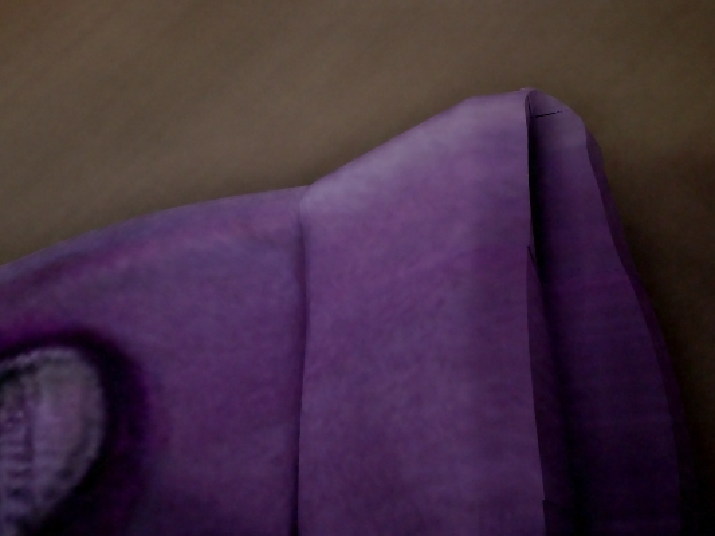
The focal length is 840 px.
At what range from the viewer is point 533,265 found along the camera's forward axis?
0.106 metres

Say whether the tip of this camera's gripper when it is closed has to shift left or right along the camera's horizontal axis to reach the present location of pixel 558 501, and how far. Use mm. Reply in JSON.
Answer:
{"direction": "right", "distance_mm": 20}

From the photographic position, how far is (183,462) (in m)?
0.112

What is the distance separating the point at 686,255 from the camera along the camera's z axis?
5.76 inches

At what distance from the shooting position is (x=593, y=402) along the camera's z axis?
104 millimetres

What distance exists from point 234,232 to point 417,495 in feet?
0.161

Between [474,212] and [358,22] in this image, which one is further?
[358,22]

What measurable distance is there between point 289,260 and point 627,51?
0.085 metres

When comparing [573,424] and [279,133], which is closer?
[573,424]

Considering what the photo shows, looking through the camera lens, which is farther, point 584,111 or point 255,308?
point 584,111

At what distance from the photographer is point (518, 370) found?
95mm

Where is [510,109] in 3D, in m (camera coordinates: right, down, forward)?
(0.021, -0.022, 0.114)

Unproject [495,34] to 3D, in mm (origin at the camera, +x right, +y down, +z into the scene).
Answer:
(28, -47, 169)

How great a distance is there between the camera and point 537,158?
0.393 feet

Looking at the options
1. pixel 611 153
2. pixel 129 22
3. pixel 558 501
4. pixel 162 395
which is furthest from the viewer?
pixel 129 22

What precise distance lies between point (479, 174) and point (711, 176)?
0.064 metres

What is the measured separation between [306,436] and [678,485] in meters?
0.046

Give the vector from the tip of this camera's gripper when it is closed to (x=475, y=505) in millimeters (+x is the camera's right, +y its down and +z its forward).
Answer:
(10, 1, 2)

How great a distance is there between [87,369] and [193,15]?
0.091 meters

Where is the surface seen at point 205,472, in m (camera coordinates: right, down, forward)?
(-0.020, 0.027, 0.111)

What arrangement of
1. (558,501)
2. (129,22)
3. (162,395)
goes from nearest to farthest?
(558,501)
(162,395)
(129,22)

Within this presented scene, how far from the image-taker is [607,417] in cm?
10.3

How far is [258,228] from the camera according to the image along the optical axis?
0.405 feet

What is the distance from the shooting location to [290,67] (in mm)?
172

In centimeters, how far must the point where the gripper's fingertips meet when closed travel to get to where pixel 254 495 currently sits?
2.7

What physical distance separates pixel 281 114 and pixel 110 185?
37mm
